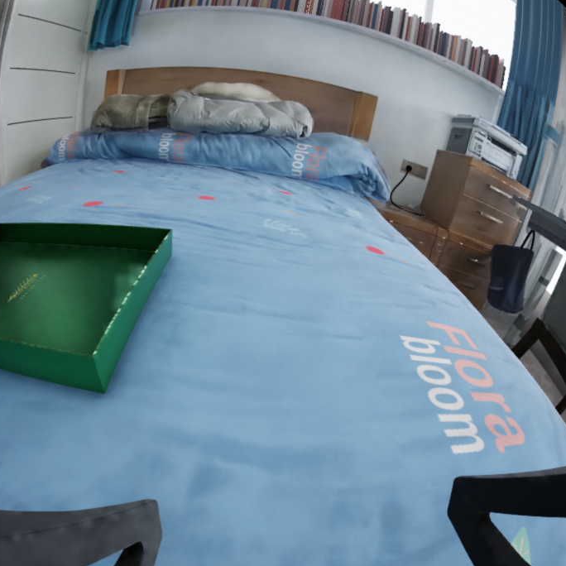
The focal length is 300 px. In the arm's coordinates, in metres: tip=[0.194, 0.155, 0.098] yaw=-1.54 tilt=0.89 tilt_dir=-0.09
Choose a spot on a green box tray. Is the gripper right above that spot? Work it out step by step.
Green box tray: pixel (79, 305)
Spot straight below the gripper: (269, 557)
Offset right in the picture: about -0.180 m
Offset up in the picture: about 0.177 m
Picture right, in the arm's axes = (cos(yaw), sin(yaw)) = (cos(-1.54), sin(-1.54)) = (0.031, -1.000)
Picture up, in the arm's axes = (-sin(yaw), cos(yaw)) = (1.000, 0.031)
Move = offset right * picture right + offset up * picture up = -0.180 * (0.031, -1.000) + 0.177 * (1.000, 0.031) = (0.171, 0.185) m
New position = tip + move = (0.194, 0.155) + (0.171, 0.185) = (0.365, 0.340) m
Length of the move = sqrt(0.171^2 + 0.185^2) = 0.252 m
Lined up (within 0.02 m)? 0.252 >= 0.02, so no
